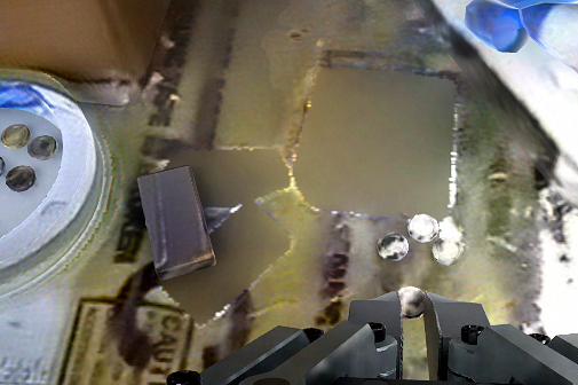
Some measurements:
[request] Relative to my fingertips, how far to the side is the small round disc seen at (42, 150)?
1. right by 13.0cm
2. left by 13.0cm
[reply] 2
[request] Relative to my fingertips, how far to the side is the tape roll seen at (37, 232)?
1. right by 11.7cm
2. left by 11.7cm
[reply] 2
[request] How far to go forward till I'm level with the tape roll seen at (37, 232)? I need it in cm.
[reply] 1.6cm
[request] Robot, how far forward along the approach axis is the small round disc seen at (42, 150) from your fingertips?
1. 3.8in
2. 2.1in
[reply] 2
